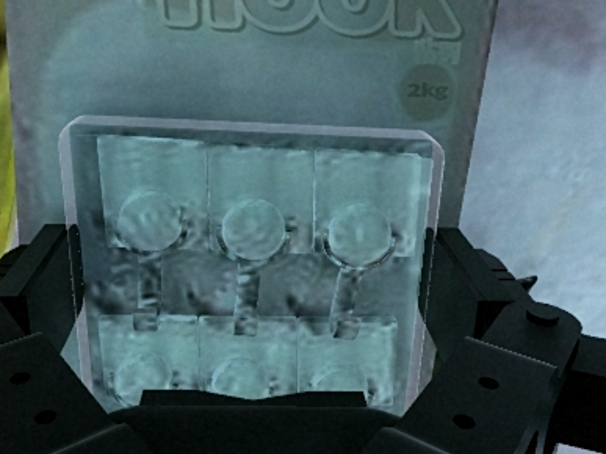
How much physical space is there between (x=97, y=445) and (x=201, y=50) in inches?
3.52

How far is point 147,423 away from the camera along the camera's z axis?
0.081 m

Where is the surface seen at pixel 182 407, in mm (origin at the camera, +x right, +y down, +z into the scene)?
(-16, 24, 84)

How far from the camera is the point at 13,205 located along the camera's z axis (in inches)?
6.53

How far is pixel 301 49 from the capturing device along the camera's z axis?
0.133 metres

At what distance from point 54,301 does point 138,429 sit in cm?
5.5

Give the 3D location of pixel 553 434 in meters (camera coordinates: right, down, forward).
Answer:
(0.040, 0.034, 0.110)

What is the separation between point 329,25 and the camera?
13.2 cm

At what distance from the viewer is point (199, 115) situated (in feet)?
0.448

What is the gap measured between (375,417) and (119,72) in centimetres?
8.9

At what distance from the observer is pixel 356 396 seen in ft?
0.296

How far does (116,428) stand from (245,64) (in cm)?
8.7

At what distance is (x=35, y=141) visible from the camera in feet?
0.444

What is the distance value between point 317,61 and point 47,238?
2.73 inches

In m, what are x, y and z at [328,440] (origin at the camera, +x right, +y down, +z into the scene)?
(0.003, 0.026, 0.080)

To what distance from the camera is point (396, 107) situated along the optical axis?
0.140 m

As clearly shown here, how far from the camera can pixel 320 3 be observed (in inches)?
5.11
